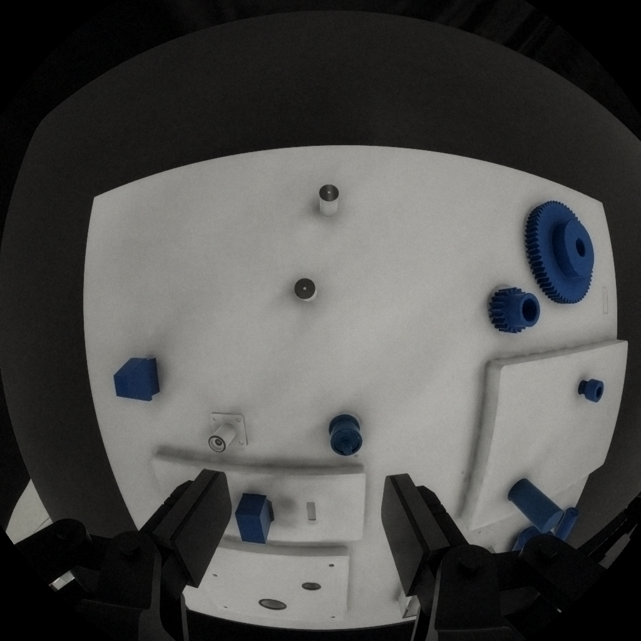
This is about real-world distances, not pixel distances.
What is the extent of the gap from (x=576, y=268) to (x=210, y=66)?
0.276 meters

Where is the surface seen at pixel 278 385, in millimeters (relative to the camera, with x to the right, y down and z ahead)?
(-19, 30, 115)

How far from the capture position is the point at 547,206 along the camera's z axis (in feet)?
0.329

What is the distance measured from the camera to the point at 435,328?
4.46 inches

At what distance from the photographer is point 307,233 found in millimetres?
113

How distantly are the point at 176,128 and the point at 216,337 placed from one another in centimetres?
13.9

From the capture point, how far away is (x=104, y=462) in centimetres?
12.6

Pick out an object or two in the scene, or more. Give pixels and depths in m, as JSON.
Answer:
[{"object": "small blue gear", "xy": [518, 313], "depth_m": 0.092}, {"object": "large blue gear", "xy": [553, 230], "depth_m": 0.101}, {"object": "small blue fastener", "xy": [590, 393], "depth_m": 0.087}, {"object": "blue peg", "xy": [531, 496], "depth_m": 0.085}]

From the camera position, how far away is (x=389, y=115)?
0.117m

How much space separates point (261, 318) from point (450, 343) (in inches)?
3.49

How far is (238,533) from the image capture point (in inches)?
4.30

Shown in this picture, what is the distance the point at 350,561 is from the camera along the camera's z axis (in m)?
0.118

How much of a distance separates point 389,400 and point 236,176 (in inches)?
5.19

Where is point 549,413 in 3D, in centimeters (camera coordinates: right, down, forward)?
(12.7, 5.2, 10.0)

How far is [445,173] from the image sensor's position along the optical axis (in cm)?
11.1
